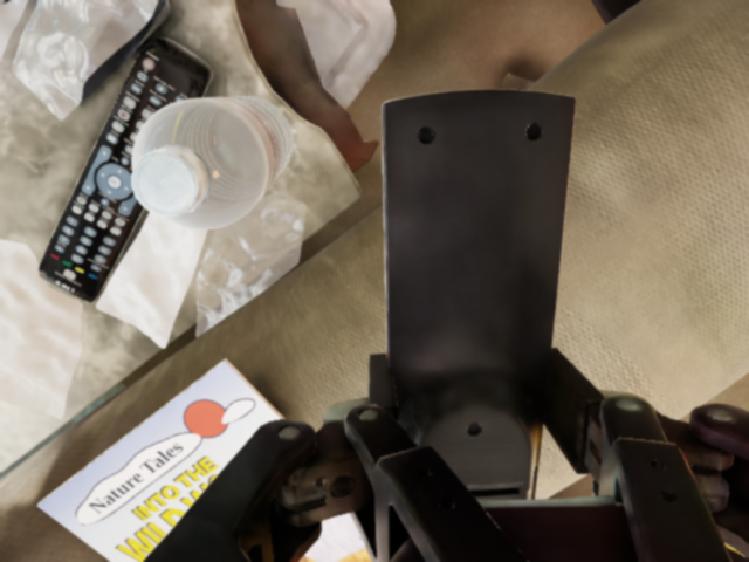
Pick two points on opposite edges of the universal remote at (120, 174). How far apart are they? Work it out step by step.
Real span ~ 20.7 cm
Opposite edges: (62, 291), (184, 47)
Span in the image = sqrt((184 - 62)**2 + (291 - 47)**2) = 273 px
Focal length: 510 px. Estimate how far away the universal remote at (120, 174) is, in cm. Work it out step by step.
Depth = focal length * real span / span in the image = 510 * 20.7 / 273 = 38.7 cm
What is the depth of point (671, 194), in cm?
27.2
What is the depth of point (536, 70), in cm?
92.0
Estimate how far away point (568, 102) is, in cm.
12.7
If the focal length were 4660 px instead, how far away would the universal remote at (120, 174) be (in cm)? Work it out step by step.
Depth = focal length * real span / span in the image = 4660 * 20.7 / 273 = 353.3 cm
